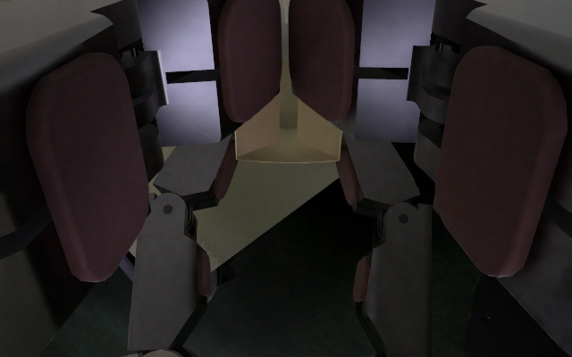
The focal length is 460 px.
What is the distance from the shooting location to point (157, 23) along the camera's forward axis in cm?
9.3

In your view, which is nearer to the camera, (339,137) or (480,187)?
(480,187)

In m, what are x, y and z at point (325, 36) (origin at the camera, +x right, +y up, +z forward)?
(0.009, 0.033, 0.105)

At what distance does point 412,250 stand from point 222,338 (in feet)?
4.084

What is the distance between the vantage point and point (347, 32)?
9.7cm

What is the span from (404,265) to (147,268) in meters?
0.124

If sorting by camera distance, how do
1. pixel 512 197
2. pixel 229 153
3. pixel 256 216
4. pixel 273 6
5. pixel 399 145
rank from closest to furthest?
pixel 512 197, pixel 273 6, pixel 229 153, pixel 256 216, pixel 399 145

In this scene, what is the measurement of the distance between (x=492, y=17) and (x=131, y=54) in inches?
2.61

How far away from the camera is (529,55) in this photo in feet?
0.180

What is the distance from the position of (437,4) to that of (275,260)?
1.044 m

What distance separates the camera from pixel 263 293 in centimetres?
117.9

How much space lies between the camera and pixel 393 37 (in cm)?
9.5

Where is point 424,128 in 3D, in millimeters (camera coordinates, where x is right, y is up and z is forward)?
(30, 11, 99)

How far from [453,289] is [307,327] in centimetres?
40.9

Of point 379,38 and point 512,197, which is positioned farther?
point 379,38

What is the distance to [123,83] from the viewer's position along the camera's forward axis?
0.067 meters

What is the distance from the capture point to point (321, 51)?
109 millimetres

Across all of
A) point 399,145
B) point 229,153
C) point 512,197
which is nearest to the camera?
point 512,197

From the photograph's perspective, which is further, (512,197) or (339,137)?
(339,137)

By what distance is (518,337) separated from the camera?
586 millimetres

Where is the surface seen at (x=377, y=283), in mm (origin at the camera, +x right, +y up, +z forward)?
(44, -50, 220)

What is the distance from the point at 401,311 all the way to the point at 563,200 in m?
0.176

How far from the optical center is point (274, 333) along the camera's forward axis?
123.4cm
